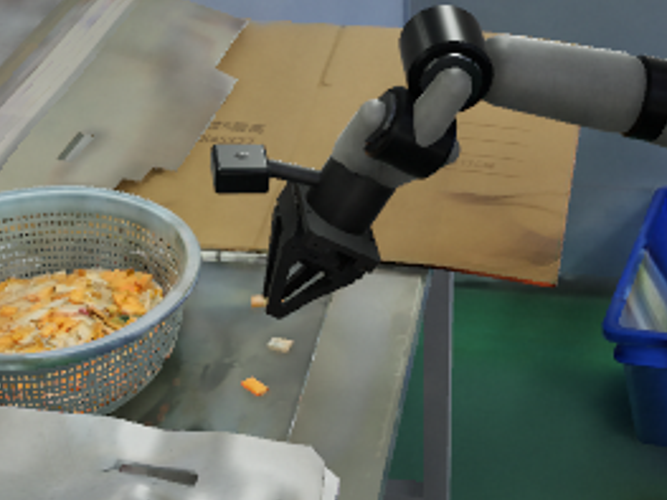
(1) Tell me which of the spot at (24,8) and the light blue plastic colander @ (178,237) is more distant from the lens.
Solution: spot at (24,8)
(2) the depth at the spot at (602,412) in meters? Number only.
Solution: 2.73
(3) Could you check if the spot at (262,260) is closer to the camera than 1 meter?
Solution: No.
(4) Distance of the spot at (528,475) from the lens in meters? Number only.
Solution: 2.62
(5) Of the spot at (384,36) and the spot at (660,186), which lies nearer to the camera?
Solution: spot at (384,36)
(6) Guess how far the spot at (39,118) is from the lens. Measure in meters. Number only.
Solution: 1.84
